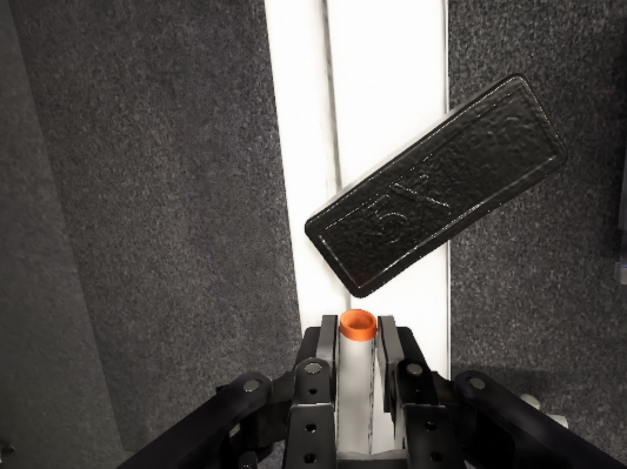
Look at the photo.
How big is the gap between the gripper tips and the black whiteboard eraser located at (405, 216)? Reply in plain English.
Estimated at 6.0 cm.

